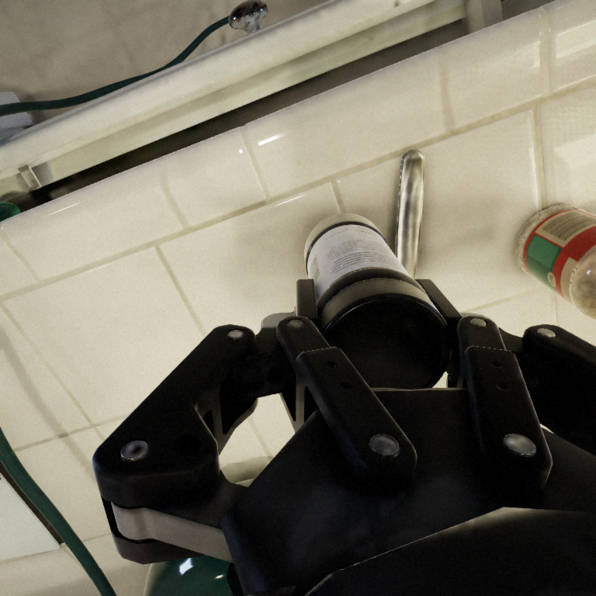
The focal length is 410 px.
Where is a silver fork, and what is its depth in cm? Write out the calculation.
Position in the image: (415, 183)
Edges: (396, 212), (422, 214)
Size in the image = √((422 − 396)² + (214 − 212)²) = 26 px
Actual size ≈ 1.5 cm
Distance = focal length × actual size / size in the image = 410 × 1.5 / 26 = 23.7 cm
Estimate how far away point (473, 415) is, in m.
0.090
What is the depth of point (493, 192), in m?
0.233
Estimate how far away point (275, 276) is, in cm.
25.3
